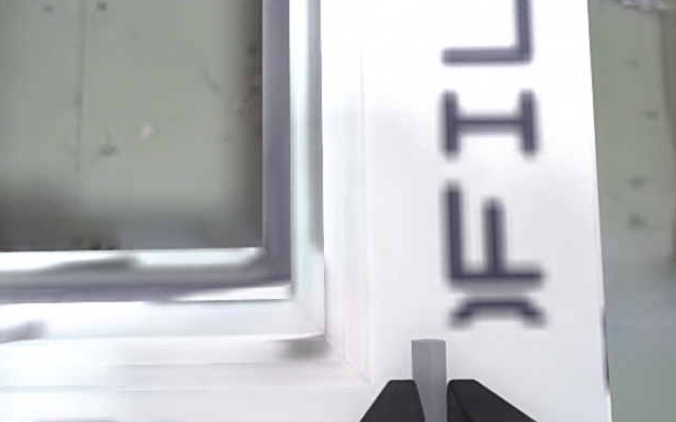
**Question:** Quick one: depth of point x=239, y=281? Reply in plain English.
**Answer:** Approximately 0.184m.

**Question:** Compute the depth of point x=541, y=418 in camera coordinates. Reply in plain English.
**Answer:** Depth: 0.109m.

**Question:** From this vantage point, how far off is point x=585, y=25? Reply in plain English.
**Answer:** 0.118m.

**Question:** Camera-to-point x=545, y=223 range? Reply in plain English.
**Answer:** 0.113m or so.

